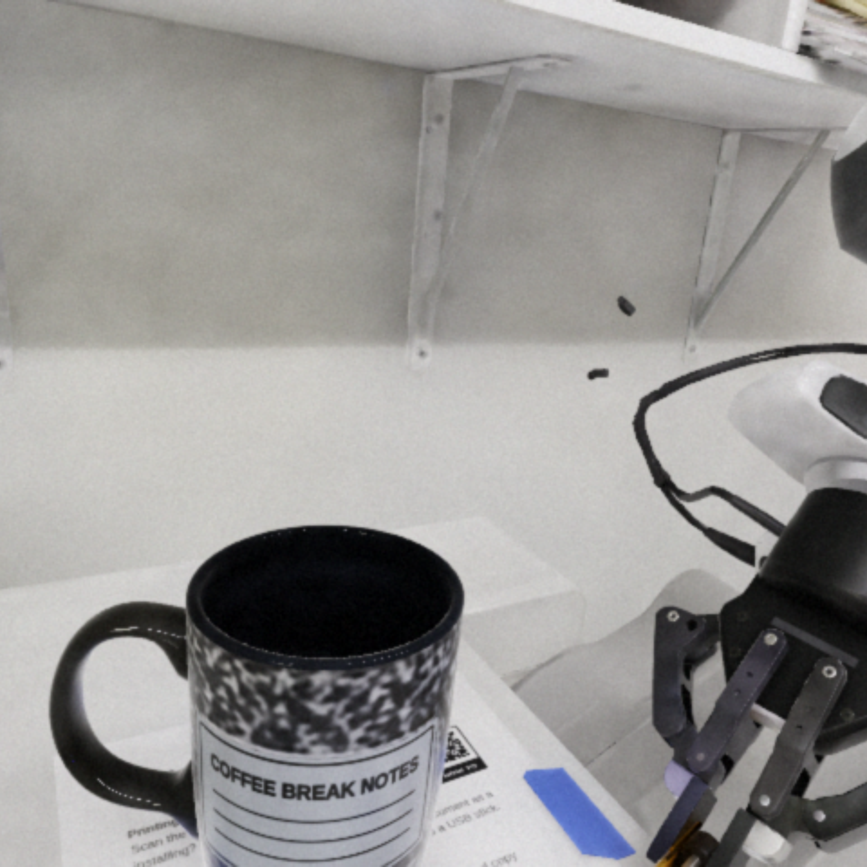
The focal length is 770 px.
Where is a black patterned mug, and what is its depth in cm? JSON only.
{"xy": [342, 772], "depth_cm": 22.1}
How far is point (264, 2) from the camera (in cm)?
50.5
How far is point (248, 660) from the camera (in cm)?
21.0
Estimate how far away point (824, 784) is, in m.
0.467
